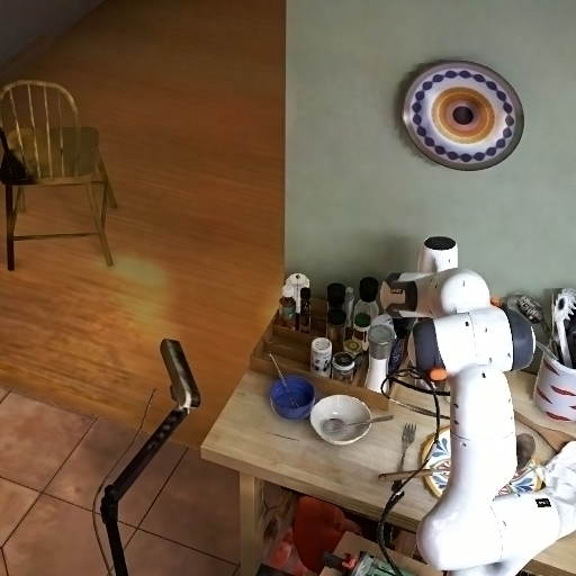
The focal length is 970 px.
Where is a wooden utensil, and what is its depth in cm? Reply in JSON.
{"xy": [551, 439], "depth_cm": 226.7}
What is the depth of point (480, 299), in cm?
171.9
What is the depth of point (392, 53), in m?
2.044
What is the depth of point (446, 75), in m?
1.996
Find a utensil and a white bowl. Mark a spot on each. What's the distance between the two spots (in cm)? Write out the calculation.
Utensil: at (563, 302), depth ≈ 223.7 cm
White bowl: at (332, 404), depth ≈ 230.4 cm
Gap across the image ≈ 58.1 cm
Depth gap = 230.4 - 223.7 = 6.7 cm
Straight-line distance = √(gap across the image² + depth gap²) = √(58.1² + 6.7²) = 58.5 cm
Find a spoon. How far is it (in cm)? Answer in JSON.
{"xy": [332, 426], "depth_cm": 228.0}
